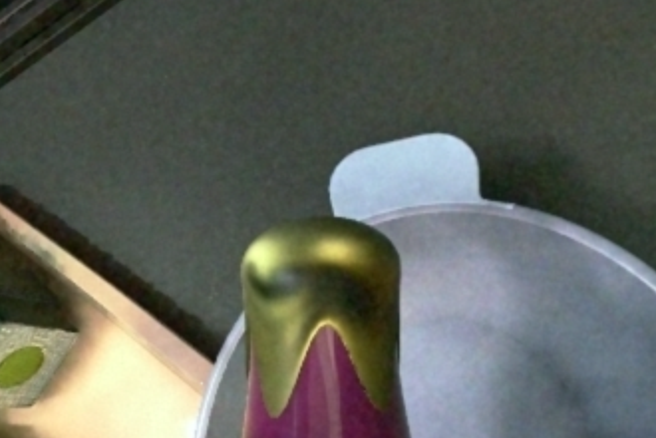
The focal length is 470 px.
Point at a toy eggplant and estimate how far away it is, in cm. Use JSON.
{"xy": [325, 311], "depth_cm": 5.9}
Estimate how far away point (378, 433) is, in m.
0.062
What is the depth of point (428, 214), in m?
0.110
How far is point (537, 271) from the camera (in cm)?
12.4
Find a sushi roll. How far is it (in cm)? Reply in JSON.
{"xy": [0, 331], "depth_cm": 15.9}
